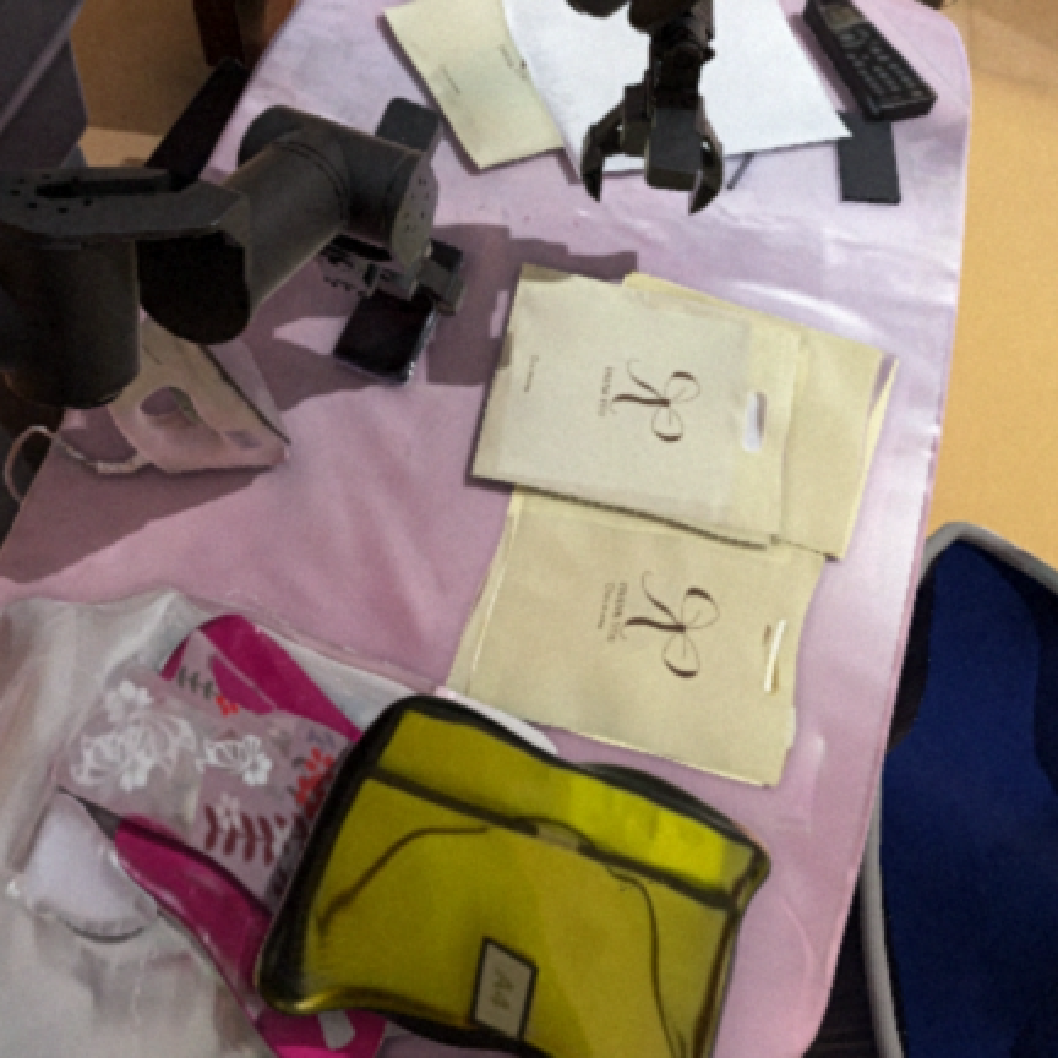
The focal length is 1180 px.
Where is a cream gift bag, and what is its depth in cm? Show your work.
Position in the image: (613, 407)
Edges: (499, 368), (788, 428)
Size in pixels = sqrt((788 - 499)^2 + (428 - 368)^2) = 295 px
Actual size ≈ 30.9 cm
Distance from the camera = focal length * actual size / size in pixels = 1180 * 30.9 / 295 = 123.6 cm
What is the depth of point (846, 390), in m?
1.295
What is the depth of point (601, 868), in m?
0.989
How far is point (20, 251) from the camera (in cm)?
63.0
